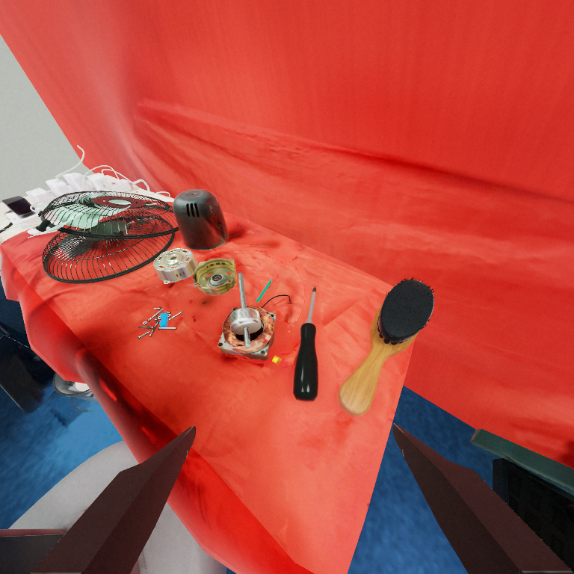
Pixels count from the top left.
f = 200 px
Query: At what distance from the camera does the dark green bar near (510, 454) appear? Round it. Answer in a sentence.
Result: It's about 61cm away.
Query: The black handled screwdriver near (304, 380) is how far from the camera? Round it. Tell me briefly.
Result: Roughly 25cm.
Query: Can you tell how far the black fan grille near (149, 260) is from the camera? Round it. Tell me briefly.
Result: Roughly 45cm from the viewpoint.
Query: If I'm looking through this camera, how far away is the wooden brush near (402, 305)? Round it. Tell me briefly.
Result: About 31cm.
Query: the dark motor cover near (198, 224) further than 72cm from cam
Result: No.
